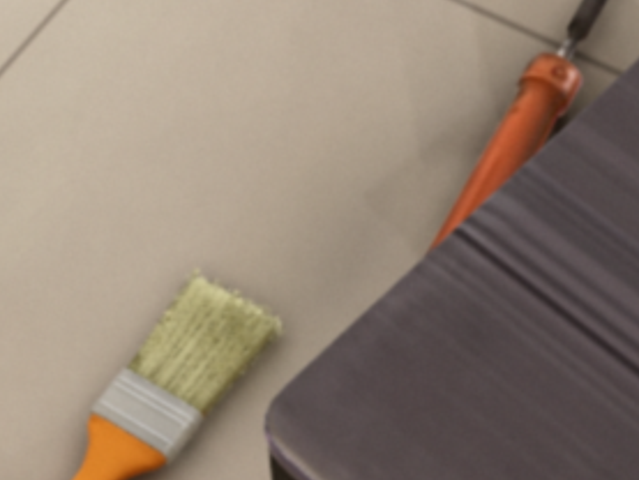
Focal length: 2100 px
How much distance separates the camera from the soldering iron @ <508, 141>, in cm? 82.1 centimetres.
How much distance separates the camera from the spot at <630, 252>, in cm? 39.4 centimetres.
How much distance separates the camera from the orange handled paint brush @ <148, 393>, in cm? 78.9 centimetres.
How much distance separates the camera from the spot at <337, 105>, in cm? 86.4 centimetres.
How much distance separates the camera from the spot at <3, 294>, in cm? 83.3 centimetres.
How much distance separates the camera from the spot at <610, 236>, in cm? 39.6 centimetres.
Which lies at the greater depth: the spot at <552, 280> or the spot at <137, 268>? The spot at <137, 268> is further away.
